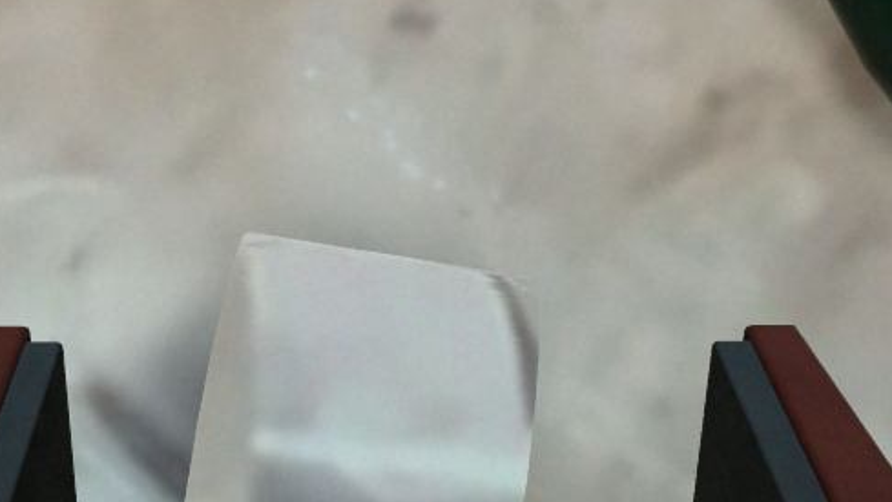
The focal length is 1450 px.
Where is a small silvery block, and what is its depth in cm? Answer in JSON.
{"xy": [316, 369], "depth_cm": 15.1}
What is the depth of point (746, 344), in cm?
12.1
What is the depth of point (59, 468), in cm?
12.0
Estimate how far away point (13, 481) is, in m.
0.10
